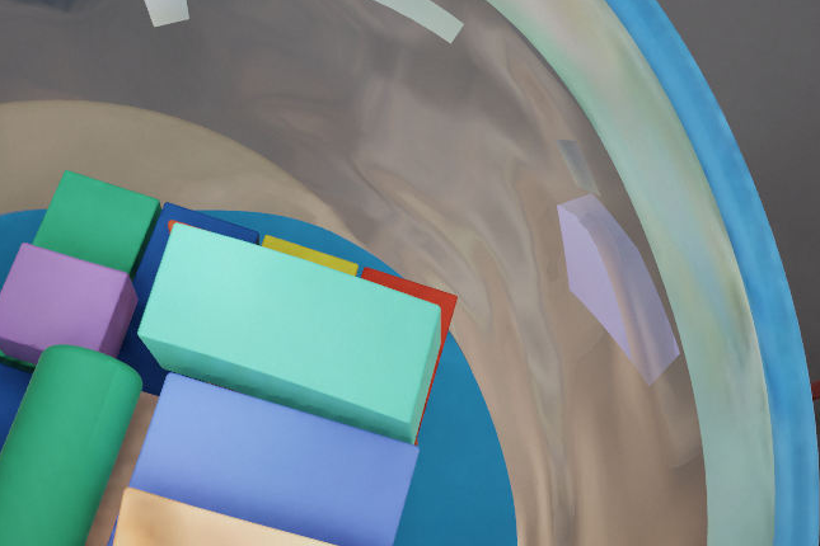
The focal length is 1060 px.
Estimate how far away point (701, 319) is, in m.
0.238
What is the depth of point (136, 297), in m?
0.378
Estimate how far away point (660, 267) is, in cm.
25.4
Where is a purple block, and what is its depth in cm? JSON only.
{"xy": [27, 310], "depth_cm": 34.6}
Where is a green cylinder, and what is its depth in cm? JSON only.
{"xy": [40, 531], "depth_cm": 29.0}
